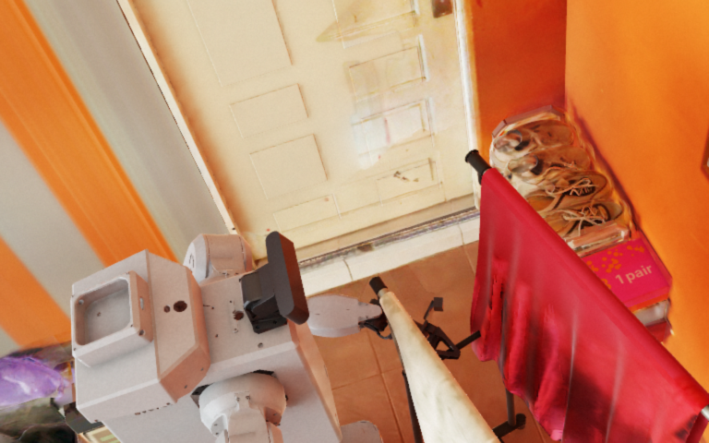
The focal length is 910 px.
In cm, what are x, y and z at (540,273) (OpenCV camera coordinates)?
(33.4, 9.4, 164.0)

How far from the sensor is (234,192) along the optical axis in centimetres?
281.3

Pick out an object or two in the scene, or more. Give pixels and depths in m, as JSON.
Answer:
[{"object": "shoe box", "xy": [647, 312], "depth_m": 2.477}, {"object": "purple plastic bag", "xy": [29, 377], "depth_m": 3.080}, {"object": "cream cloth", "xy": [432, 407], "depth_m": 1.818}, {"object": "shoe rack", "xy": [602, 245], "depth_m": 2.508}, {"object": "red towel", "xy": [558, 318], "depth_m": 1.700}]

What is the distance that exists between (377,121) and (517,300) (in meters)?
1.072

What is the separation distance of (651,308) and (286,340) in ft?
4.194

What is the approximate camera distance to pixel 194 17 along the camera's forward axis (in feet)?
7.471

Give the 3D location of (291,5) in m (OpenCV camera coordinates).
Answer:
(-0.161, -0.551, 2.327)

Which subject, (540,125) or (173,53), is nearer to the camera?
(173,53)

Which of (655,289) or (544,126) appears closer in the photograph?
(655,289)

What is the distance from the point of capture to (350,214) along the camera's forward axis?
303.9 cm

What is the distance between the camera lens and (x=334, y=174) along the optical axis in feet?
9.407

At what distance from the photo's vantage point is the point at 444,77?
8.736 feet

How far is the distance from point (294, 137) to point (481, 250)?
96.0 cm

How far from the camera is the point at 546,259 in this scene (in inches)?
62.57

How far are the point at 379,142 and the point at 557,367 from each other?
3.703ft

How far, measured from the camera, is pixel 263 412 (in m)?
1.587

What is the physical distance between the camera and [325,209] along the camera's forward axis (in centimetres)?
298.0

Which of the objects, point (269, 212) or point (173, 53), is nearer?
point (173, 53)
